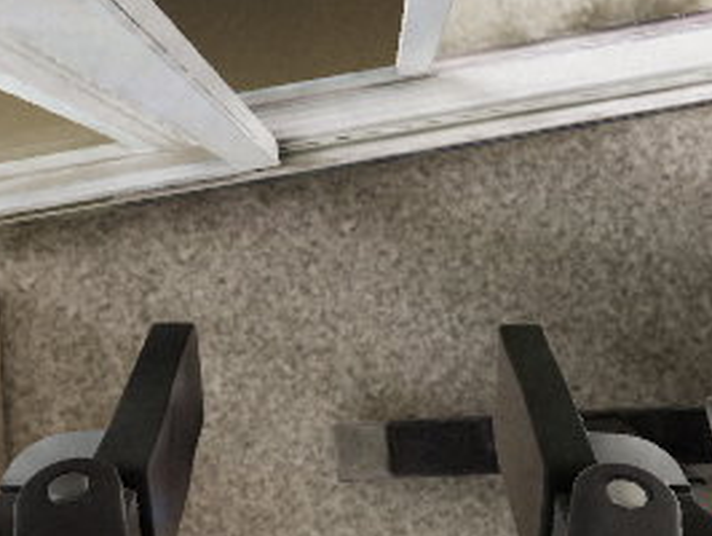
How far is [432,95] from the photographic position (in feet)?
3.84

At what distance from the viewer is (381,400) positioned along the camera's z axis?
3.960 feet

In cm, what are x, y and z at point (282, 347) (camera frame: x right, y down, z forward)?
(-11.1, 11.4, 120.8)

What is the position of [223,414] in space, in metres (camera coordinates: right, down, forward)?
(-0.198, 0.213, 1.212)

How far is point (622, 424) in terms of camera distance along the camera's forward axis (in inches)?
43.49

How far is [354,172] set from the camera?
1199mm

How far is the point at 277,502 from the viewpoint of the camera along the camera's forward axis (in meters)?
1.21

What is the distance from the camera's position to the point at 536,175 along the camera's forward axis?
1193 mm

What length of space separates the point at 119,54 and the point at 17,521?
0.43 m

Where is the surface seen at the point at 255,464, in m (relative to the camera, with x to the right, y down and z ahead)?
(-0.150, 0.288, 1.213)

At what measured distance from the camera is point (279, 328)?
1.21 m

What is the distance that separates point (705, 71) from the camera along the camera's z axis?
116.0 centimetres

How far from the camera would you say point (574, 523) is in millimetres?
90
